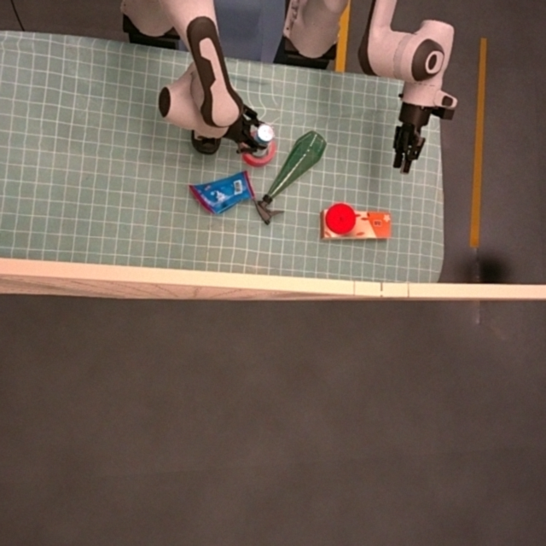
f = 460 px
- How far into the scene is the can at (260, 136), counting from the camera? Round it.
- 1.3 m
- Could you work out the distance between the red round lid at (339, 220) and the red tape roll at (263, 162)? Round it.
- 0.3 m
- Give me the direct distance from the surface at (312, 27) to the green spray bottle at (305, 151). Round it.
- 0.4 m
- How far does the surface at (312, 27) lie from the point of view of this shot? Round it.
- 1.4 m
